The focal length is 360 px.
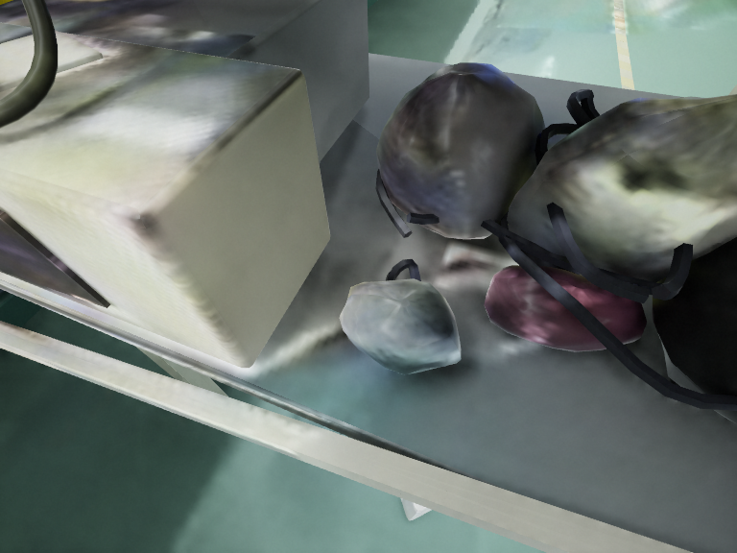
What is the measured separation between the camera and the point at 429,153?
0.687 ft

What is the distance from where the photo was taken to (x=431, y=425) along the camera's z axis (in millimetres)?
202

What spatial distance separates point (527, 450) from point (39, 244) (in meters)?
0.269

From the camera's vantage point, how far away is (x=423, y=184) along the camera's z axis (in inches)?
8.68

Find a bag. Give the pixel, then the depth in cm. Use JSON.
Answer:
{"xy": [403, 313], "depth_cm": 18.7}

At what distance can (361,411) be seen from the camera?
208 millimetres

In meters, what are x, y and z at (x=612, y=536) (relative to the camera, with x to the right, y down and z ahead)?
(0.113, 0.120, 0.166)

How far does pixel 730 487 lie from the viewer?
18.1cm

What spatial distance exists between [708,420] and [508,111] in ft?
0.674

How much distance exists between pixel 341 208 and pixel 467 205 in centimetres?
12.8

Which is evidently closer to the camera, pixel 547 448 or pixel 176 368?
pixel 547 448

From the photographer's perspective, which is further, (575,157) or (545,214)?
(545,214)

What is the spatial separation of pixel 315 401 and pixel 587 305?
161 mm

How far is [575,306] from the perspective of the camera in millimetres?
181

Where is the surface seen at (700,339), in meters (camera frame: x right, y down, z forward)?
(0.153, 0.029, 0.166)

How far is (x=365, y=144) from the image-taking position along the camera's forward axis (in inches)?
14.57

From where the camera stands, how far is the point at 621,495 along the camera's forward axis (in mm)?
180
